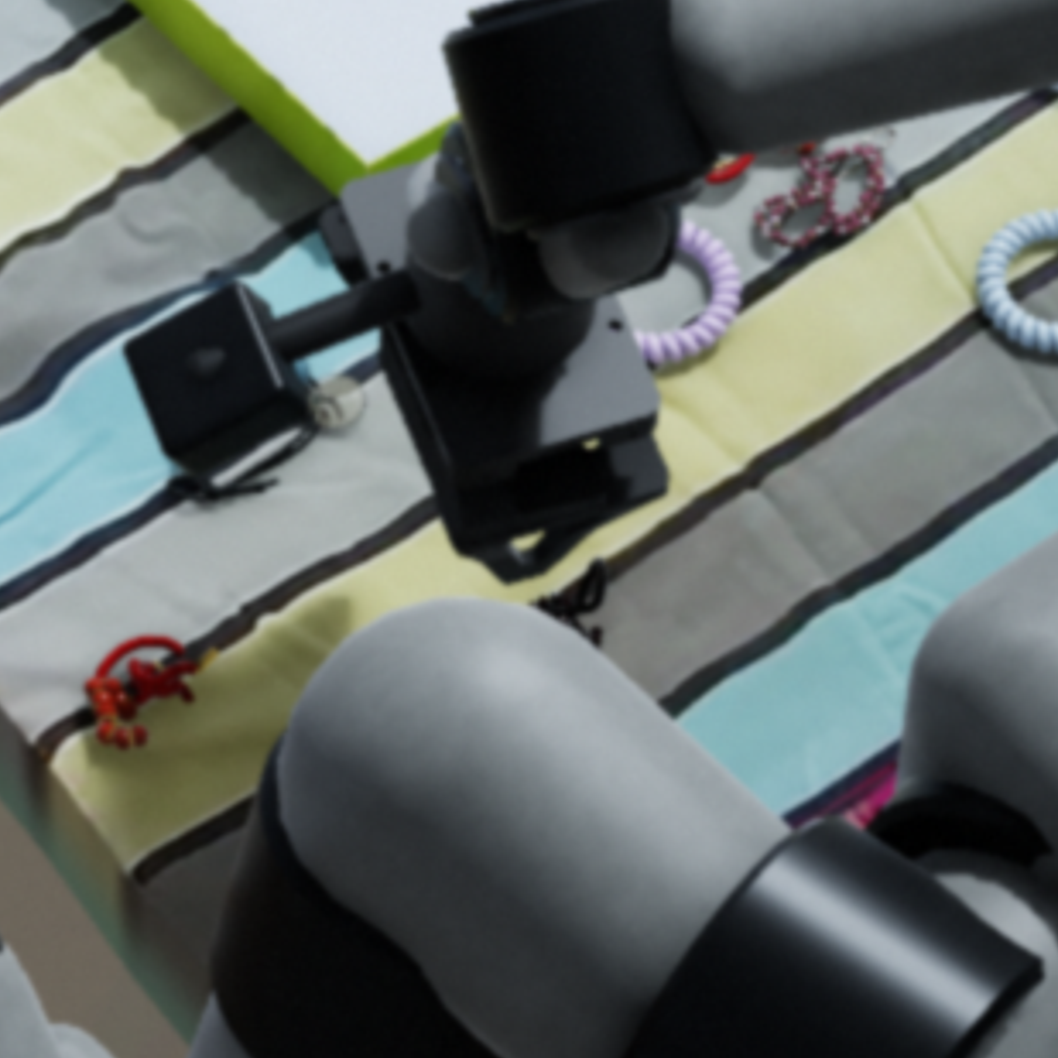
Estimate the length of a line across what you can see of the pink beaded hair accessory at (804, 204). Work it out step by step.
Real size ≈ 4.5 cm
Edge pixels: (757, 223), (883, 174)
Size in the image = √((883 - 757)² + (223 - 174)²) = 135 px
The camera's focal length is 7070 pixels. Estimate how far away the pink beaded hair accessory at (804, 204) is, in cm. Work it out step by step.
Distance from the camera = focal length × real size / size in the image = 7070 × 4.5 / 135 = 235.7 cm
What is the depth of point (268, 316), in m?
2.042
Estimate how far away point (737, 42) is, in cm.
187.2
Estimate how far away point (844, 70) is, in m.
1.872
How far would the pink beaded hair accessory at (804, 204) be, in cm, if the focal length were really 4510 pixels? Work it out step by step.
Distance from the camera = focal length × real size / size in the image = 4510 × 4.5 / 135 = 150.3 cm
